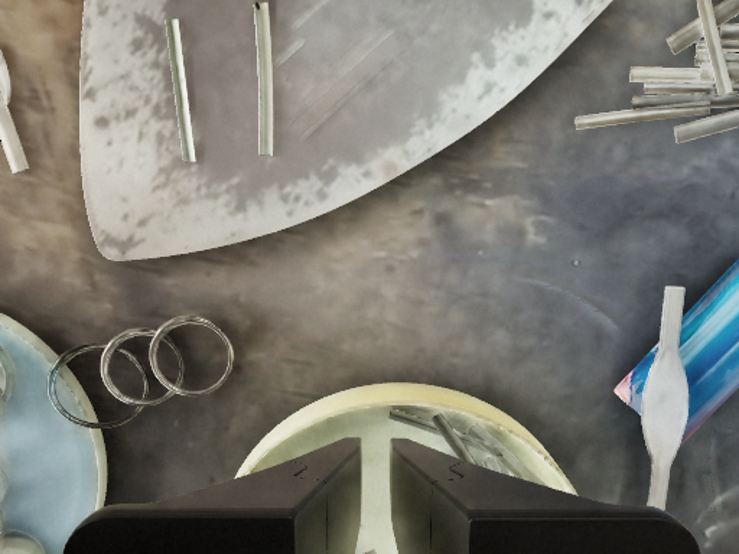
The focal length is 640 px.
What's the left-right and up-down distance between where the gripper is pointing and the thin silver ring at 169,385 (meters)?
Left by 0.06 metres, up by 0.01 metres

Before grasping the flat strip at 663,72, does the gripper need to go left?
No

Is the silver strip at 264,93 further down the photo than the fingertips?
No

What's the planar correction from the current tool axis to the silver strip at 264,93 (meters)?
Left by 0.03 metres, up by 0.08 metres

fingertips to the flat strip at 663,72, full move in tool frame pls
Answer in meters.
Right by 0.07 metres, up by 0.09 metres, forward by 0.03 metres

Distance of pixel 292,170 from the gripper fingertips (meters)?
Around 0.07 metres

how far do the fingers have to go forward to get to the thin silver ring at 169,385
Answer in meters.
Around 0.02 metres

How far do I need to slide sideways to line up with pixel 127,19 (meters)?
Left by 0.06 metres

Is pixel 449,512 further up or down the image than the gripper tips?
Down

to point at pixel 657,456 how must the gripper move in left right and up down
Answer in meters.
Right by 0.08 metres, down by 0.01 metres

